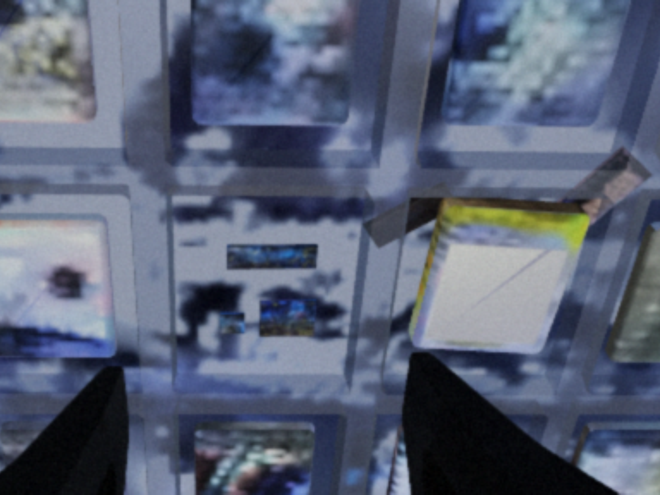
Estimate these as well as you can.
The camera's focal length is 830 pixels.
The white battery at <494, 298> sideways from the fingers: how far?
[A] right by 4.3 cm
[B] left by 4.3 cm
A

does the gripper's pointing line pass within 3 cm of the spot at pixel <456, 103>
[A] No
[B] Yes
A

For the next grasp on the spot at pixel <621, 344>, shift left or shift right?
[A] left
[B] right
B

How far sideways must you move the gripper to be aligned with the spot at pixel <516, 114>?
[A] left by 4.2 cm
[B] right by 4.2 cm
B

